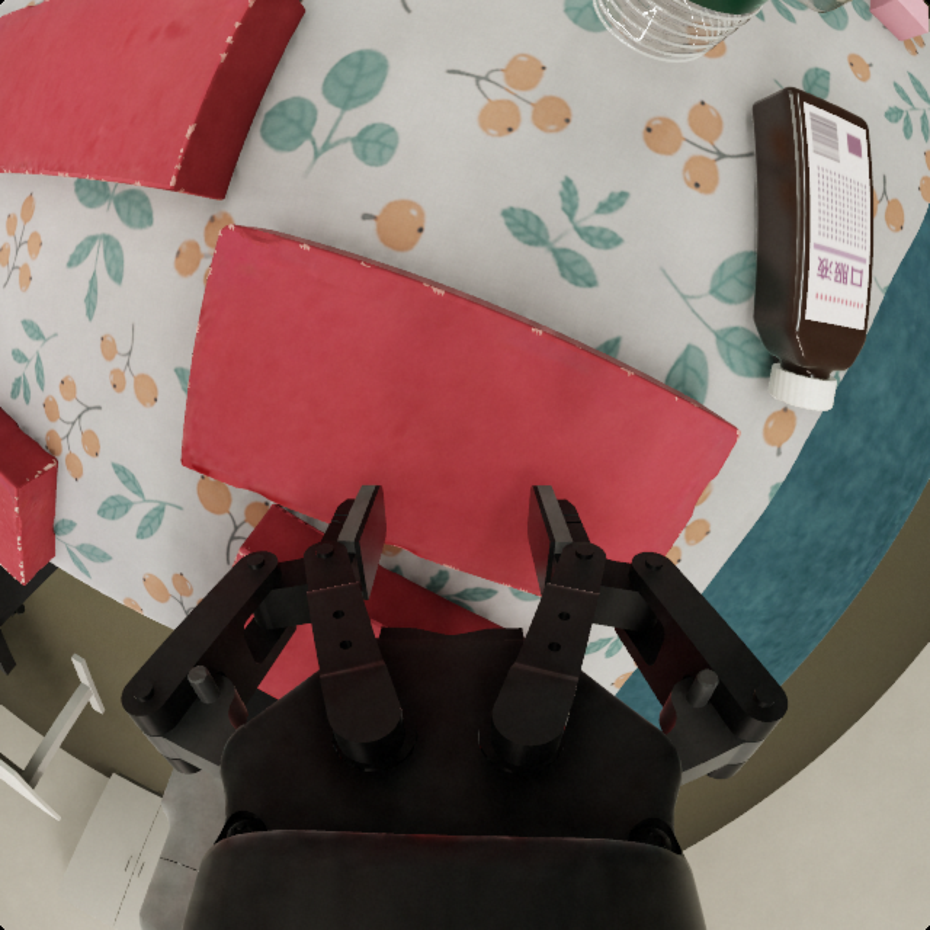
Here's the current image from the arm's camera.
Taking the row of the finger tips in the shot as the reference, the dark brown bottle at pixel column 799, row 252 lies above it.
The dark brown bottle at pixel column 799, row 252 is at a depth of 5.9 in.
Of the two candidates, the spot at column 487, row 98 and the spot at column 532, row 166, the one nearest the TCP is the spot at column 532, row 166.
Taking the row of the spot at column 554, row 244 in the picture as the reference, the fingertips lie below it.
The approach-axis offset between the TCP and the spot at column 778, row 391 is 2.2 in.
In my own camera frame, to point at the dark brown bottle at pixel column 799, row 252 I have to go up.
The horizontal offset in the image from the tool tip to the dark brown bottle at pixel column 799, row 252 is 6.1 in right.
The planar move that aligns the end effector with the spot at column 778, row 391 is 6.5 in right and 1.4 in up.
